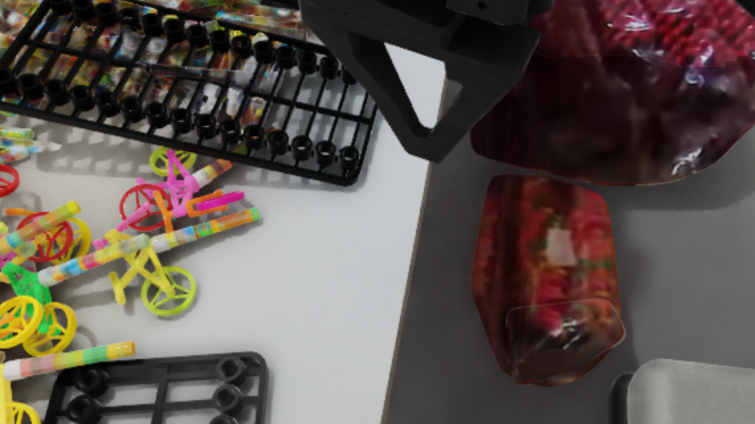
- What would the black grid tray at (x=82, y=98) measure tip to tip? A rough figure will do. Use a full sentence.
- Judging from the image, the black grid tray at (x=82, y=98) is about 23 cm long.
